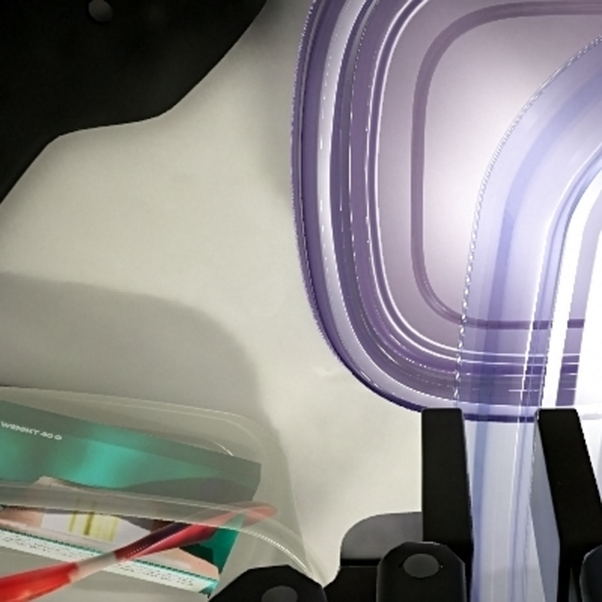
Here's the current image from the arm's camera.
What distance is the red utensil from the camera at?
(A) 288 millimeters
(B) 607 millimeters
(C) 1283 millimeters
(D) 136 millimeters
A

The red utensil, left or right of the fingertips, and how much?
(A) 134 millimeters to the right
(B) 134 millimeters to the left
B

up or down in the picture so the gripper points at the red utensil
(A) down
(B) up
A

